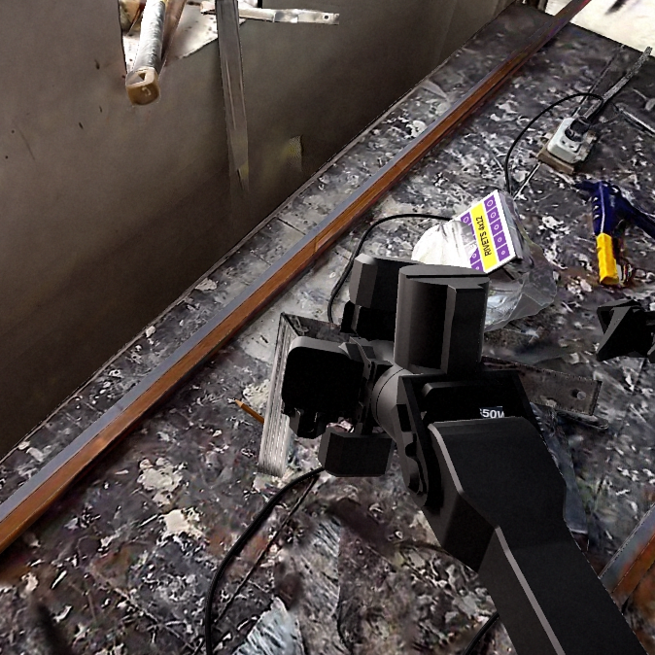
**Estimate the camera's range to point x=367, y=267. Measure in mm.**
About 465 mm

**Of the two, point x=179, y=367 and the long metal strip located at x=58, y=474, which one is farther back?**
Point x=179, y=367

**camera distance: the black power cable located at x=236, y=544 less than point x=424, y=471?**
No

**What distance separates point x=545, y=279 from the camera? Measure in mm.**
About 841 mm

